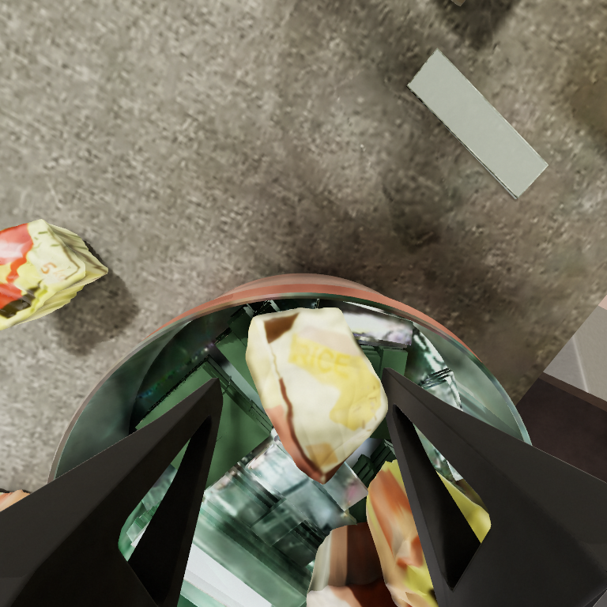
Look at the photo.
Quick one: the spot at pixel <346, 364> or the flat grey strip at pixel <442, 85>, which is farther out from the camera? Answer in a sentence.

Comparing how far the flat grey strip at pixel <442, 85> and the spot at pixel <346, 364> are from the camera, the farther is the flat grey strip at pixel <442, 85>.

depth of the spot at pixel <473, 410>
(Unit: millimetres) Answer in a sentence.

In camera coordinates, the spot at pixel <473, 410> has a depth of 152mm.

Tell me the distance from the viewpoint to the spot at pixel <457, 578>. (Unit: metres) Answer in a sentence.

The depth of the spot at pixel <457, 578> is 0.069m.

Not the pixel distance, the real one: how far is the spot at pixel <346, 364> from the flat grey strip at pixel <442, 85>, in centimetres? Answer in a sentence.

The spot at pixel <346, 364> and the flat grey strip at pixel <442, 85> are 17.0cm apart.

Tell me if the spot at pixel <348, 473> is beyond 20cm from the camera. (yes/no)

no

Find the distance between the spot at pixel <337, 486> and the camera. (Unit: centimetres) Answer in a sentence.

The camera is separated from the spot at pixel <337, 486> by 13.6cm.

